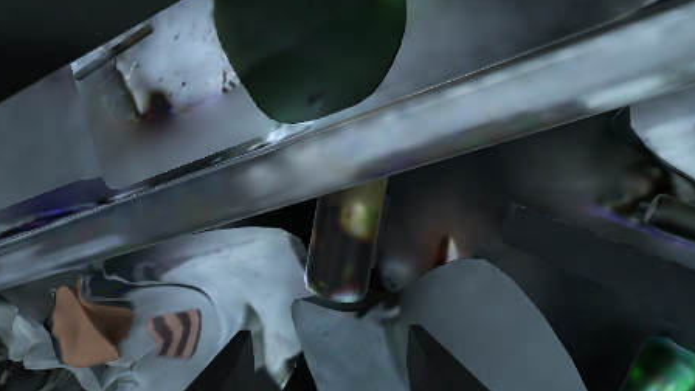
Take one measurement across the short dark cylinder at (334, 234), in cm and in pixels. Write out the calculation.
Actual size ≈ 2.2 cm
Endpoints: (312, 230), (375, 242)
Apparent size = √((375 - 312)² + (242 - 230)²) = 64 px
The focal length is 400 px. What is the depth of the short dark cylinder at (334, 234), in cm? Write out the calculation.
Depth = focal length · actual size / apparent size = 400 · 2.2 / 64 = 13.8 cm
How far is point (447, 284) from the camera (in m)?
0.134
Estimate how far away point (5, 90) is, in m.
0.118
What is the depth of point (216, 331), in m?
0.172
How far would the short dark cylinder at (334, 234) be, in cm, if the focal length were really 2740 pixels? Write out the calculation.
Depth = focal length · actual size / apparent size = 2740 · 2.2 / 64 = 94.2 cm
